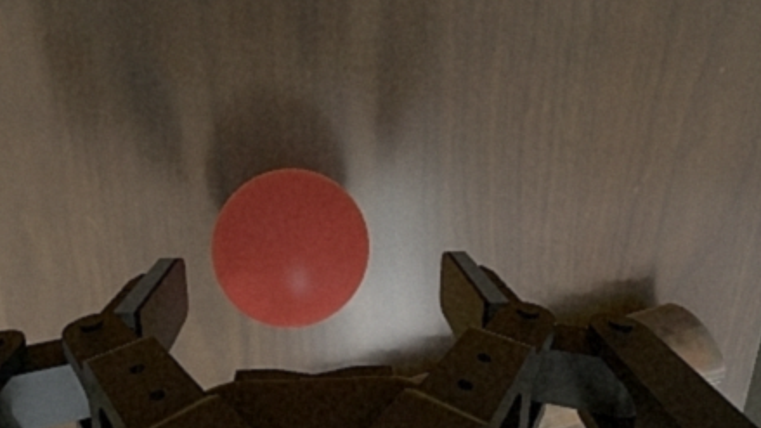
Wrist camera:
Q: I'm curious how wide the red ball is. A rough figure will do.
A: 0.06 metres.
